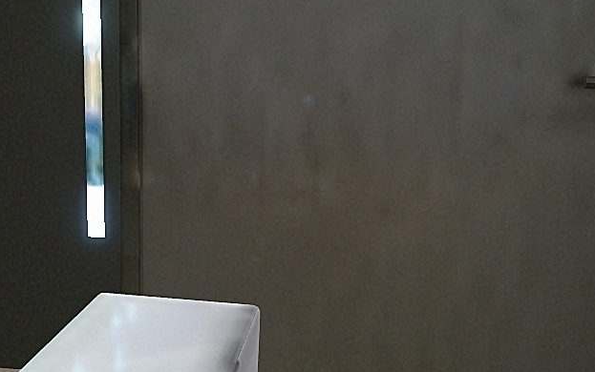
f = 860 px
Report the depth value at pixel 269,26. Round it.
150 centimeters
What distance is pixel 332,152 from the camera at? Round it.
154 centimeters
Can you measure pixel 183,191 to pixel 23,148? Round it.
31 centimeters
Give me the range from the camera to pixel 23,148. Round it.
155 centimeters
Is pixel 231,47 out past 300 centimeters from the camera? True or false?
False
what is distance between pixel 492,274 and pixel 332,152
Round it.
36 centimeters
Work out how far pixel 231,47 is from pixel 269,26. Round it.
8 centimeters
